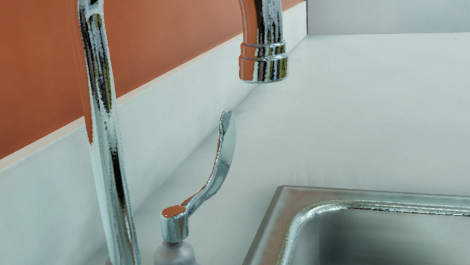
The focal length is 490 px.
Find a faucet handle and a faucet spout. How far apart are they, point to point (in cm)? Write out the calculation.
Faucet handle: at (176, 230), depth ≈ 30.6 cm
Faucet spout: at (115, 195), depth ≈ 24.6 cm
Difference across the image ≈ 3.4 cm
Depth difference = 30.6 − 24.6 = 6.0 cm
Distance = √(difference across the image² + depth difference²) = √(3.4² + 6.0²) = 6.9 cm
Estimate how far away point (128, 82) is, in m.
0.465
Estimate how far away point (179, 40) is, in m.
0.581
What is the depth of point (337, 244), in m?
0.470
